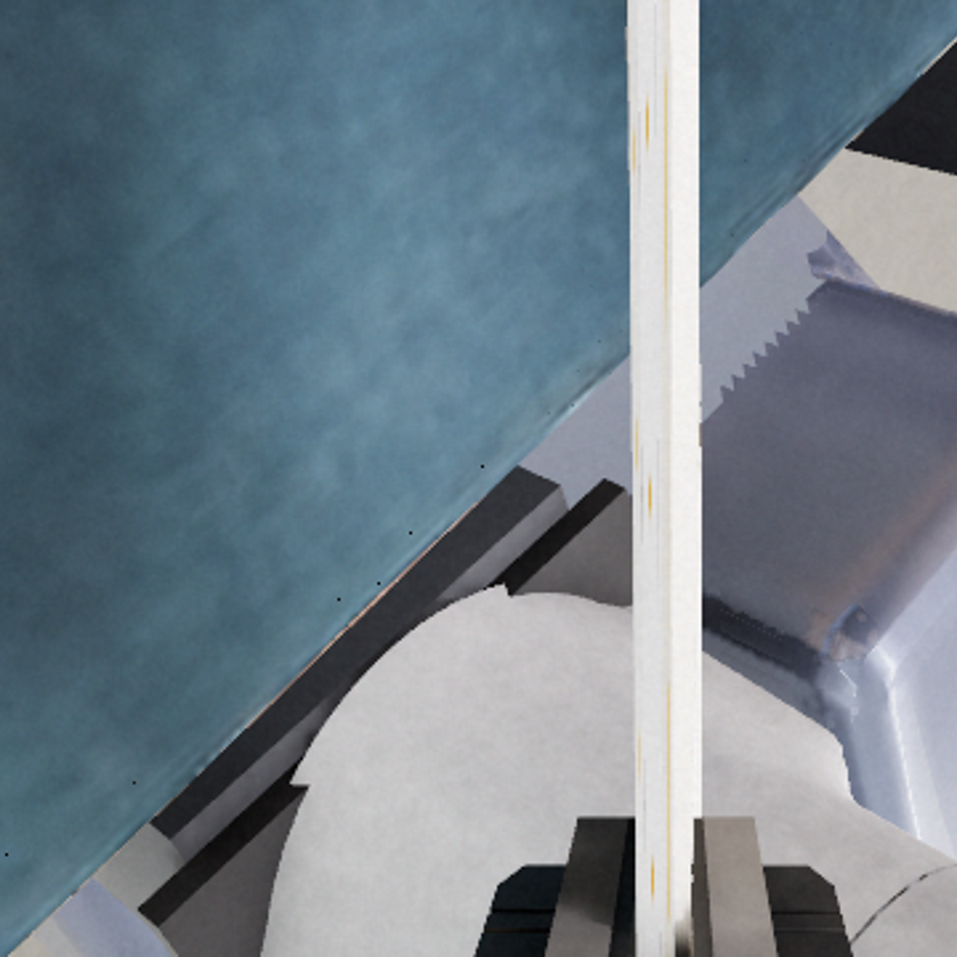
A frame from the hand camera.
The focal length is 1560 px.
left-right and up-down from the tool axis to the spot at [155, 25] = Left 10.0 cm, up 10.9 cm.
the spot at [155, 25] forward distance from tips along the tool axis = 16.1 cm.
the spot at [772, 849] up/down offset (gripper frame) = Down 6.8 cm.
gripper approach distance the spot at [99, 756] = 18.5 cm.
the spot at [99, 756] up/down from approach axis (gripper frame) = Down 4.5 cm.
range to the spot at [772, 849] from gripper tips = 20.8 cm.
